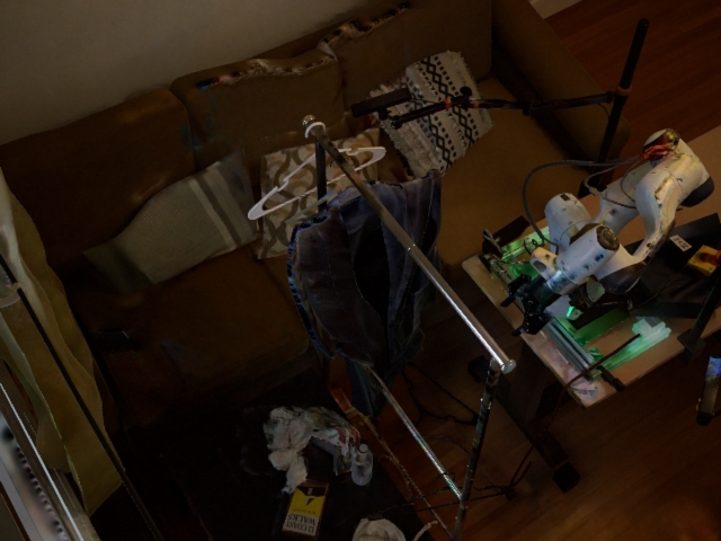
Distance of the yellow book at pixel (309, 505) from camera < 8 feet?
No
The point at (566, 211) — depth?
9.2 feet
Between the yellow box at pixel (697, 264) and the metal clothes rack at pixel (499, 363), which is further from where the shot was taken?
The yellow box
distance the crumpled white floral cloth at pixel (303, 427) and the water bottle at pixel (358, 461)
0.8 feet
